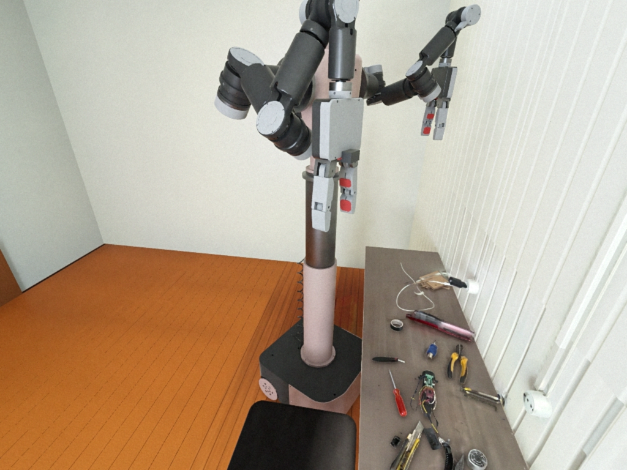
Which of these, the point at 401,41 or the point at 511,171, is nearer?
the point at 511,171

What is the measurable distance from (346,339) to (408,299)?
59.1 centimetres

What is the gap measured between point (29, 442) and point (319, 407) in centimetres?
142.1

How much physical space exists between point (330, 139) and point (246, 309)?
6.578ft

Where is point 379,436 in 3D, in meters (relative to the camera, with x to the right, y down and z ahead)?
(0.177, 0.536, 0.807)

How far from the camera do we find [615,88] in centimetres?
58.0

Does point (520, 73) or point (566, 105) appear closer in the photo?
point (566, 105)

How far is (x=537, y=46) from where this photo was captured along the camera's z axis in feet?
2.846

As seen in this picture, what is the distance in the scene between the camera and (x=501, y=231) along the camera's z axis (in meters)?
0.988

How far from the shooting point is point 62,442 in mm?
1471

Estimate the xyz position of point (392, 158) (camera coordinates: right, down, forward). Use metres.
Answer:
(0.633, -0.613, 2.417)

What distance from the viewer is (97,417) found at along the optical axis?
158.4cm

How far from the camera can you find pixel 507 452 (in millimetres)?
774

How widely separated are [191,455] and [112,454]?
37.1 centimetres

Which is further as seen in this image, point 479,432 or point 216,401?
point 216,401

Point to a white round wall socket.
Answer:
(540, 401)

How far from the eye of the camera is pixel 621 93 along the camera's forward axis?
56.4 cm

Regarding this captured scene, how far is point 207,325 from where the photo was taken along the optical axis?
2.193 m
